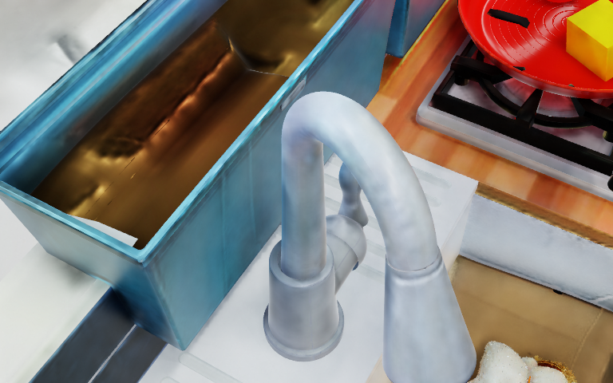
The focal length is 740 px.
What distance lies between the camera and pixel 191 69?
38.9 cm

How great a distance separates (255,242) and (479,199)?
19.8 cm

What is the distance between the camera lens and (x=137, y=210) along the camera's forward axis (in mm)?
346

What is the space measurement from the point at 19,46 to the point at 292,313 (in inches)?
50.61

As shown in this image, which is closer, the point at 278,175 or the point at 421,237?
the point at 421,237

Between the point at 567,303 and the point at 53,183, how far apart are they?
388 millimetres

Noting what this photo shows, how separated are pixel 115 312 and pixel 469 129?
11.41 inches

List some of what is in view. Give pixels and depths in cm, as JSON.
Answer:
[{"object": "gray faucet", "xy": [428, 326], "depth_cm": 28.0}]

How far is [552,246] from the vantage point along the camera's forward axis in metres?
0.535

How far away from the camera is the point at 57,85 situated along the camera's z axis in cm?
35.6

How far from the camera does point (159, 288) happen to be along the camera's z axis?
0.329 metres

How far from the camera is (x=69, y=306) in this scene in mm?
364

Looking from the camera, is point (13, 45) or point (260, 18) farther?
point (13, 45)

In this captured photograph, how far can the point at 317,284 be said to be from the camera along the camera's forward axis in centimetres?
39.2

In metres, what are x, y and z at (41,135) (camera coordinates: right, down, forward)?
(-0.126, -0.027, 0.351)

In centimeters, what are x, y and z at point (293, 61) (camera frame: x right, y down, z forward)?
(-0.8, -7.6, 43.0)

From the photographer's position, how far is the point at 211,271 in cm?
38.0

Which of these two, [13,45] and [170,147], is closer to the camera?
[170,147]
